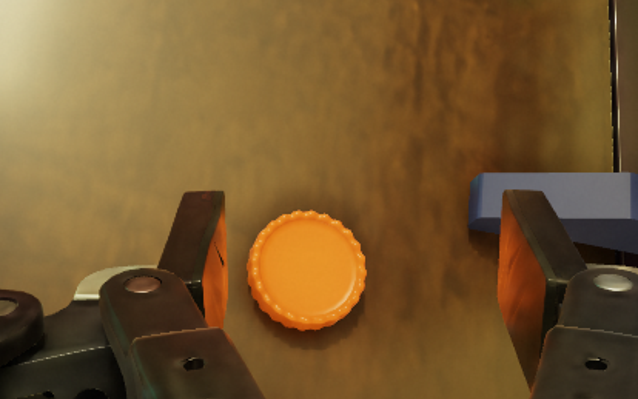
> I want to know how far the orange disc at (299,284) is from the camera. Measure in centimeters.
28.3 cm.
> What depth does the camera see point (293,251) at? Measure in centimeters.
28.6 cm.
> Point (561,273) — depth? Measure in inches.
6.0 in.
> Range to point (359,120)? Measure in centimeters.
31.1 cm.
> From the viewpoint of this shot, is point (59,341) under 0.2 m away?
Yep.
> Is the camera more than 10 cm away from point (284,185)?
Yep.
